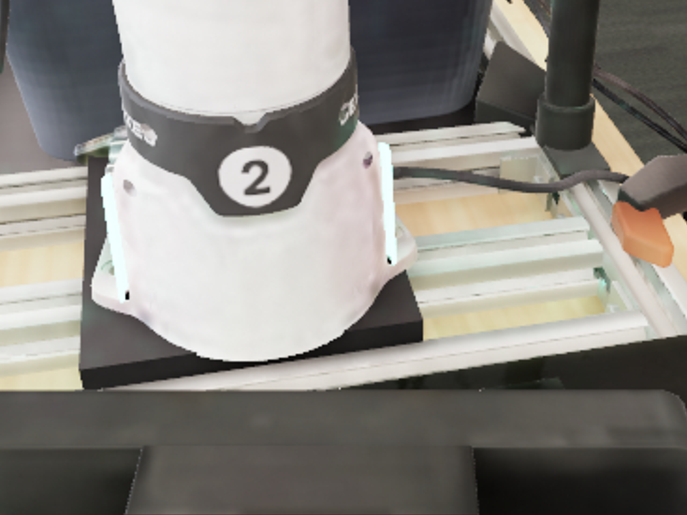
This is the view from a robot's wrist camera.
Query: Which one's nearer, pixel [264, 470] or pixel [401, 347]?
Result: pixel [264, 470]
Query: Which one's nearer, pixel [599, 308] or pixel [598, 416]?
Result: pixel [598, 416]
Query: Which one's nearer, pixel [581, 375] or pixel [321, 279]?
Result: pixel [581, 375]
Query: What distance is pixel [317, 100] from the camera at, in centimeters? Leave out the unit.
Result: 47.9
